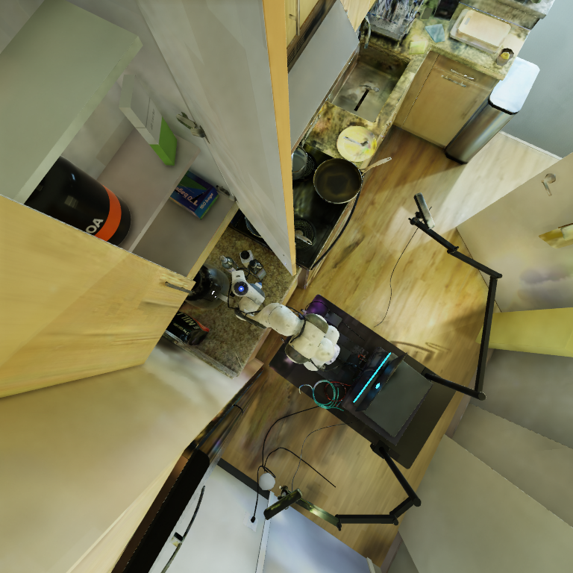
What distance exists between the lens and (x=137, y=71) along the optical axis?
634 millimetres

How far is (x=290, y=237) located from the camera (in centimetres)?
65.9

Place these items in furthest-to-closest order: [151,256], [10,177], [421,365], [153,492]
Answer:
[421,365], [151,256], [153,492], [10,177]

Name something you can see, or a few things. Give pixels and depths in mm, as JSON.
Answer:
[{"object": "laptop", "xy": [386, 402], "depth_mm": 1598}, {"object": "large skillet", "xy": [333, 173], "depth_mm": 1768}]

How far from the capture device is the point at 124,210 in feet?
2.53

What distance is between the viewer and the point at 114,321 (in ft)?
2.60

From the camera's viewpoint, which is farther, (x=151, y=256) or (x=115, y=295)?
(x=151, y=256)

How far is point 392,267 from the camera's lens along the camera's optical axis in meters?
2.65

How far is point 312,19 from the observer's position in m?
0.90

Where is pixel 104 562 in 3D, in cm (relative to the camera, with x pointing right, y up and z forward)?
(-41.0, -62.4, 59.5)

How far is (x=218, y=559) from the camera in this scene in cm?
155.2

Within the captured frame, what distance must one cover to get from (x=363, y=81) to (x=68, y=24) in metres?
2.25

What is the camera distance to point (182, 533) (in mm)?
1573

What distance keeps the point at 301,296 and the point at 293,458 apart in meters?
1.50

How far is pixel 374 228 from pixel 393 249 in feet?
0.94

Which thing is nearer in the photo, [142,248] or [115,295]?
[115,295]

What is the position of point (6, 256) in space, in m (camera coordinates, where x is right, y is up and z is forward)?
(-0.474, 0.051, 0.446)

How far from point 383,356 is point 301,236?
919mm
